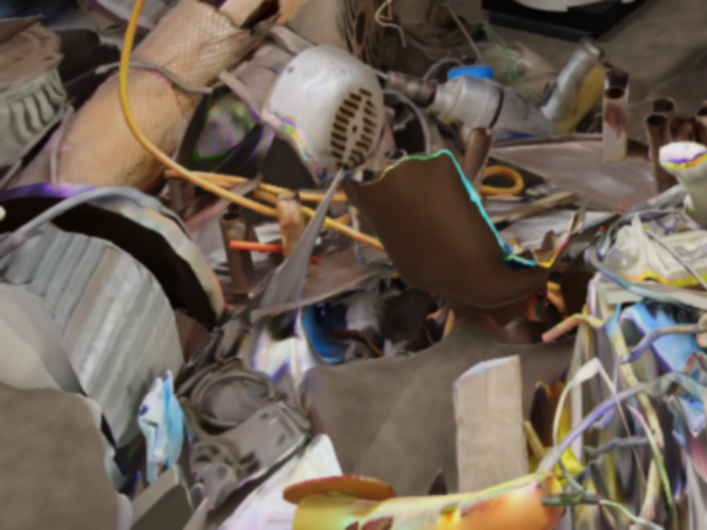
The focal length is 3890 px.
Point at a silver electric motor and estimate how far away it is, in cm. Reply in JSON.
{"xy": [305, 79], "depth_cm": 403.0}
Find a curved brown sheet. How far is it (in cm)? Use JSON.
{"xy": [489, 272], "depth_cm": 376.8}
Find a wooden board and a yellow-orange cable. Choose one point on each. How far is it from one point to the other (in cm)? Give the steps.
Wooden board: pixel (485, 462), depth ≈ 361.4 cm
Yellow-orange cable: pixel (217, 185), depth ≈ 391.4 cm
Gap in the image plane ≈ 38.2 cm
Depth gap = 391.4 - 361.4 = 30.0 cm
Distance = √(gap in the image plane² + depth gap²) = √(38.2² + 30.0²) = 48.6 cm
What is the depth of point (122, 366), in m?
3.64
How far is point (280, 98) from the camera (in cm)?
402.7
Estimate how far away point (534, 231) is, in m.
3.97
